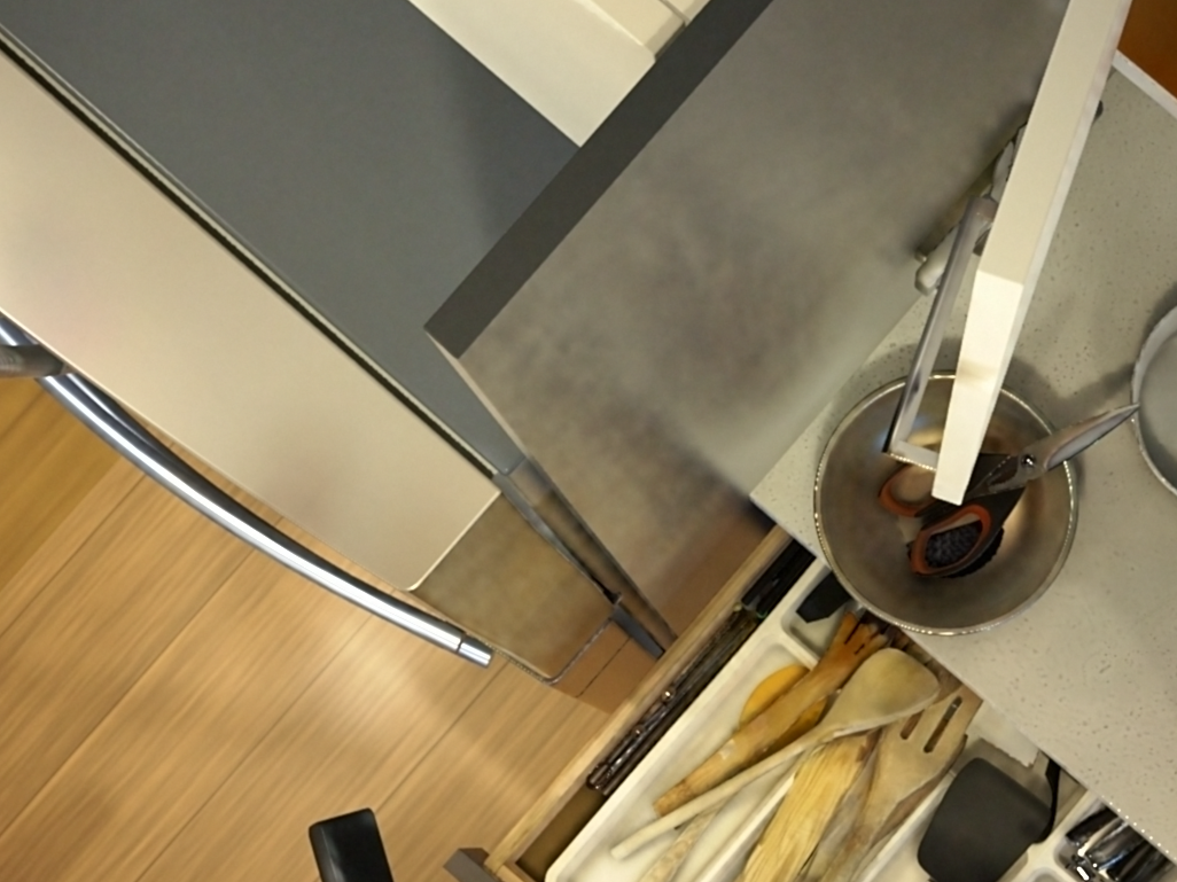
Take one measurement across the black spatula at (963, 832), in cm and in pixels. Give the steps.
True size ~ 7.3 cm
Edges: (935, 812), (1011, 866)
Apparent size = sqrt((1011 - 935)**2 + (866 - 812)**2) = 93 px
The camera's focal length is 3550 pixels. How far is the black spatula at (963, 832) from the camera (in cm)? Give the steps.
Depth = focal length * true size / apparent size = 3550 * 7.3 / 93 = 278.7 cm
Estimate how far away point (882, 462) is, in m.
2.716
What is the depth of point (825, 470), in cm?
265.0
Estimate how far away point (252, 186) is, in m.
1.914
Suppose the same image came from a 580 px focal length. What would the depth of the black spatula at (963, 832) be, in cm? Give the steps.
Depth = focal length * true size / apparent size = 580 * 7.3 / 93 = 45.5 cm
